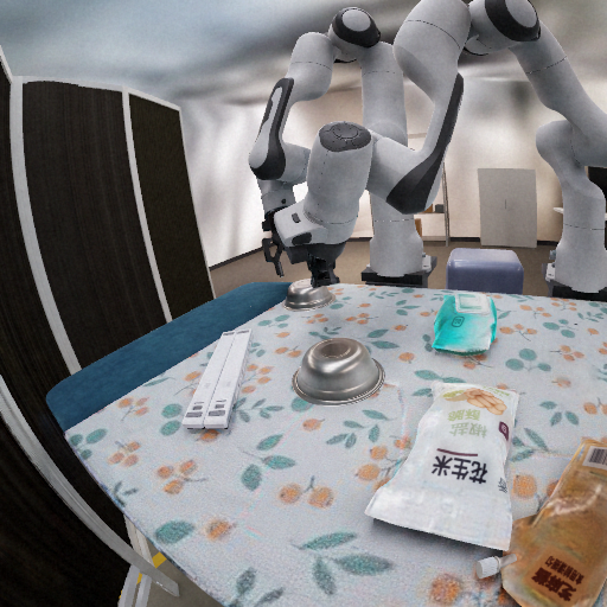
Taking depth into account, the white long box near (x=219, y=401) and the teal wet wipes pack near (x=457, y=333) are 14.1 in apart.
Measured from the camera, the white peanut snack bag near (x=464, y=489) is 7.3 in away.
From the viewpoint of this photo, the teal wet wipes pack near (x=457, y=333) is 16.7 in away.
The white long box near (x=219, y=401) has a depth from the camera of 14.7 in.
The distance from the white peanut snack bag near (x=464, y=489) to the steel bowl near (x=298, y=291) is 21.3 in.
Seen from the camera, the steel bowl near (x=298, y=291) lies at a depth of 26.7 in.
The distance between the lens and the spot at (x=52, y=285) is 29.6 in.
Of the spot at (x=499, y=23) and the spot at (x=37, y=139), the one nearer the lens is the spot at (x=499, y=23).
